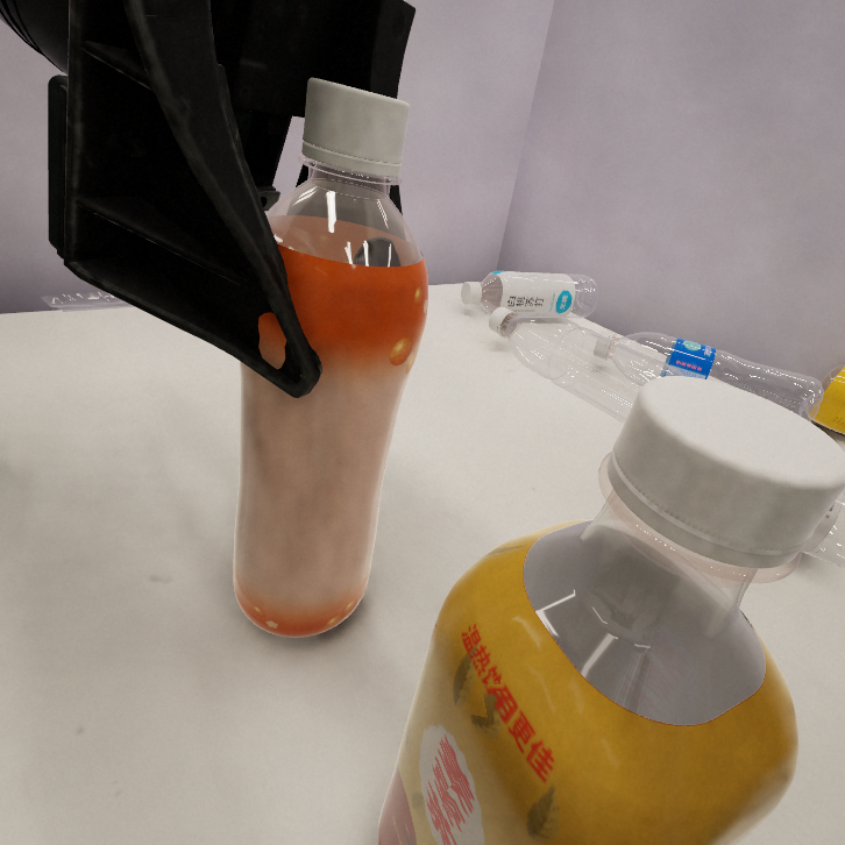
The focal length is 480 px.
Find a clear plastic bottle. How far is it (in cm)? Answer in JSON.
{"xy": [615, 368], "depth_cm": 44.1}
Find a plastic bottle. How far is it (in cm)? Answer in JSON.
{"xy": [335, 286], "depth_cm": 13.9}
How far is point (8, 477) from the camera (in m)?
0.28
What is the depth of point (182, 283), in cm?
15.4
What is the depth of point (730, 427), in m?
0.07
